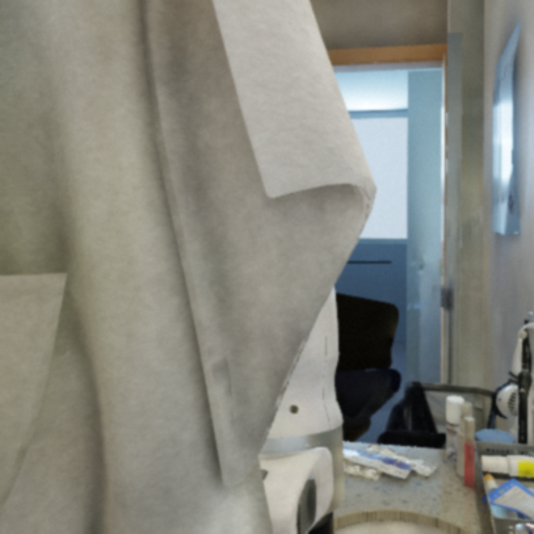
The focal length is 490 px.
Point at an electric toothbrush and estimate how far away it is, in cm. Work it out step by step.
Position in the image: (528, 407)
Edge pixels: (524, 372), (524, 444)
Span in pixels = 444 - 372 = 72 px
True span: about 12.8 cm
Depth = focal length * true span / span in pixels = 490 * 12.8 / 72 = 87.1 cm
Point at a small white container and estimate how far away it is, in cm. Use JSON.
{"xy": [525, 463], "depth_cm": 83.8}
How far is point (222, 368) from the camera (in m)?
0.188
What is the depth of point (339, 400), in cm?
205.2
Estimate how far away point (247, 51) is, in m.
0.122
